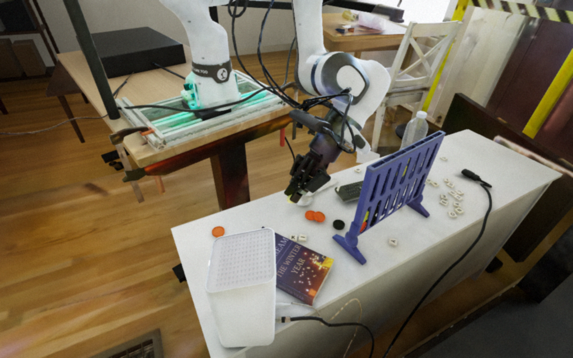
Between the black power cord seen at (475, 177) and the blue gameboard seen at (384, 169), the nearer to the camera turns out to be the blue gameboard.
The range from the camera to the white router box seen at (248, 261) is 42.8 cm.
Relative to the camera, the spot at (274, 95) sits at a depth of 105.3 cm.
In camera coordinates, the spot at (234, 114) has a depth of 94.3 cm.
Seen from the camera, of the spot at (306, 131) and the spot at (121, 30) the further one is the spot at (306, 131).
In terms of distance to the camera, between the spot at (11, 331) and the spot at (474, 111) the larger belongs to the spot at (474, 111).
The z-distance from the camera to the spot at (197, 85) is 87.6 cm.
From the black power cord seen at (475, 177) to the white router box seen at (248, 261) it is 83.3 cm.
